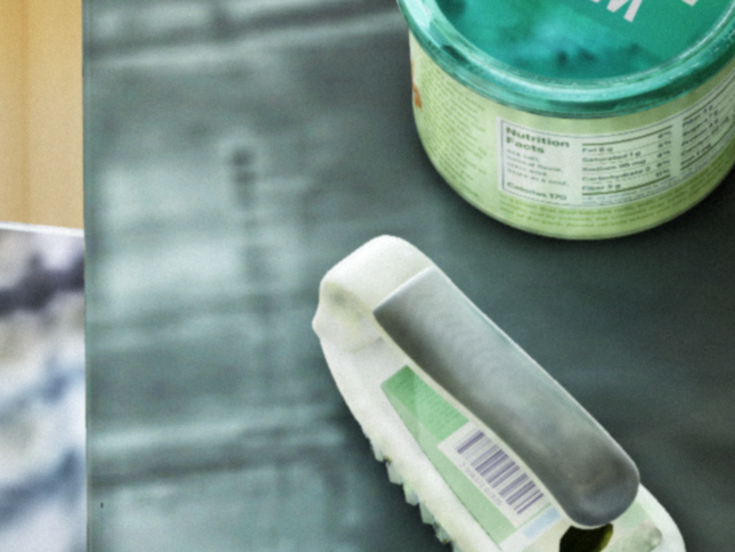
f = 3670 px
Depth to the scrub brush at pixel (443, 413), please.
roughly 825 mm
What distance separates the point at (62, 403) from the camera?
roughly 1195 mm
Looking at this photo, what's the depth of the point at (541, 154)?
roughly 850 mm
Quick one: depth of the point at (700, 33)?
roughly 834 mm
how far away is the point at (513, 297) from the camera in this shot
roughly 873 mm
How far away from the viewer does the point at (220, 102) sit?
roughly 906 mm
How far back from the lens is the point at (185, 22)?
roughly 918 mm
